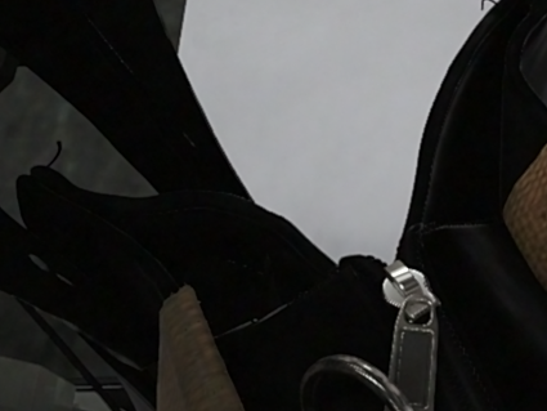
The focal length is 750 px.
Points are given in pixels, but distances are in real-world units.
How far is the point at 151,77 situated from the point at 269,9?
0.303 m

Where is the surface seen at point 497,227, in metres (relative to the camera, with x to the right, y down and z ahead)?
(0.047, 0.004, 0.154)

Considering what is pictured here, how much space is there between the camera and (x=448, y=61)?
0.395 meters

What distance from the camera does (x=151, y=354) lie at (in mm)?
146

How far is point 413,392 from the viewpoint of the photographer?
0.378 feet

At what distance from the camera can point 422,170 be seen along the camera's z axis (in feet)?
0.473

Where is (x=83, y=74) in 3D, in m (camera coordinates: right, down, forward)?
(-0.035, -0.024, 0.153)

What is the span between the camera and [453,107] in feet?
0.514

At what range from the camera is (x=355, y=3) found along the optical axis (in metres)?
0.427

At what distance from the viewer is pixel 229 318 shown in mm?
210

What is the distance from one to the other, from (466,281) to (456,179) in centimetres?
4.6

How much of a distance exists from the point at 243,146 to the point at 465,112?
227 mm

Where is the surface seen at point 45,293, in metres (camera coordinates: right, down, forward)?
(-0.038, 0.015, 0.135)

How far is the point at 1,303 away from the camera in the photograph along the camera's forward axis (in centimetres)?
124.2

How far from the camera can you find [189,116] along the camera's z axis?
147 mm

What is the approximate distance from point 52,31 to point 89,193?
0.029m
